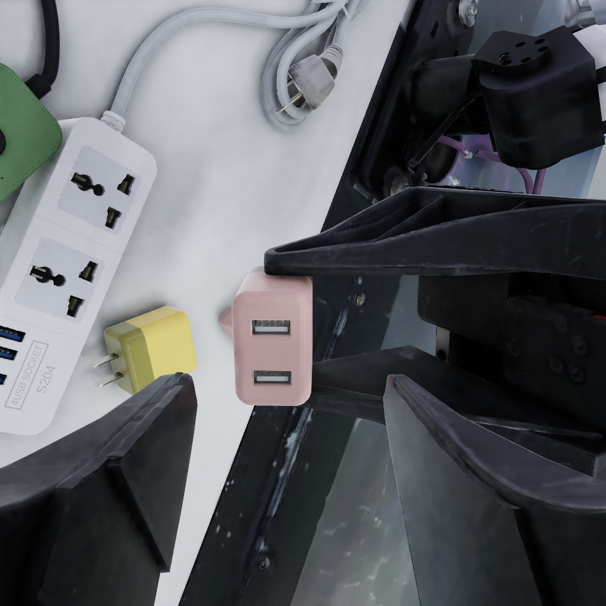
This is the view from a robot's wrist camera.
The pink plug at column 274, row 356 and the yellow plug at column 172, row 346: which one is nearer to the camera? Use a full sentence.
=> Looking at the pink plug at column 274, row 356 and the yellow plug at column 172, row 346, the camera sits closer to the pink plug.
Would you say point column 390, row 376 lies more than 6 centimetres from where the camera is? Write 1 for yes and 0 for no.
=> 1
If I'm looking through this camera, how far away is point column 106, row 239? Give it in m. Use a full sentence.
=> The distance between the lens and point column 106, row 239 is 0.283 metres.
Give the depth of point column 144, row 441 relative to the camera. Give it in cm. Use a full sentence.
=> Relative to the camera, point column 144, row 441 sits at a depth of 10.2 centimetres.
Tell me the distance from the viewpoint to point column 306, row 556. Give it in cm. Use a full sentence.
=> In camera coordinates, point column 306, row 556 has a depth of 50.6 centimetres.
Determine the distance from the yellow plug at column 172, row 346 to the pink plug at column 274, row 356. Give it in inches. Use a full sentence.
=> The distance from the yellow plug at column 172, row 346 to the pink plug at column 274, row 356 is 6.4 inches.
